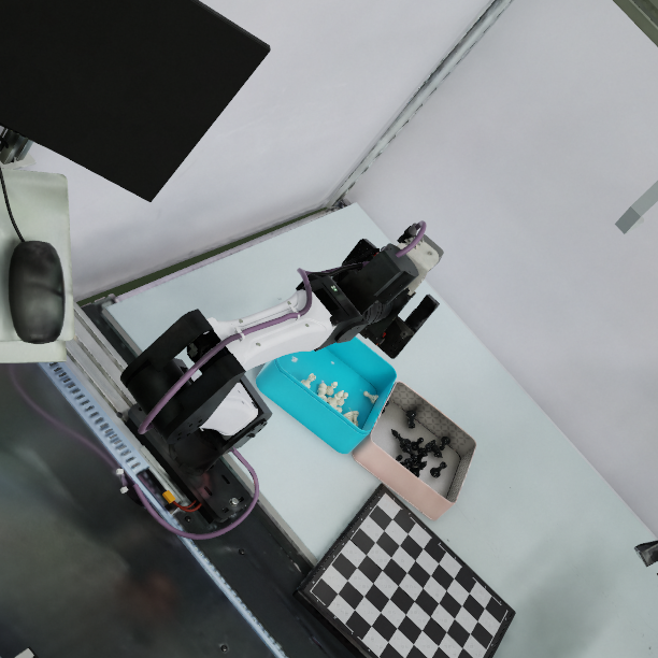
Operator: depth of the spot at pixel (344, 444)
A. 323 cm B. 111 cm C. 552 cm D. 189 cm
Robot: D
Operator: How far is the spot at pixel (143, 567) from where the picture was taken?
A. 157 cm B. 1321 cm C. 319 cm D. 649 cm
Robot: A
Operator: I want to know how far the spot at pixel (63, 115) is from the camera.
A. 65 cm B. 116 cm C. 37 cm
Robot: B
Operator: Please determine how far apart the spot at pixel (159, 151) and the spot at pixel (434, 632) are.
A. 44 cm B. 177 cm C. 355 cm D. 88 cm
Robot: D
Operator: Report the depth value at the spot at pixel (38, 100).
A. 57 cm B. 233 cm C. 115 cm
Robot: C
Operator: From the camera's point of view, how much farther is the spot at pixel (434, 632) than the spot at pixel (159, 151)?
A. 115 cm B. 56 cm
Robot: B
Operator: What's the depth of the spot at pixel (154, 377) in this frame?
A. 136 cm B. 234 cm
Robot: A
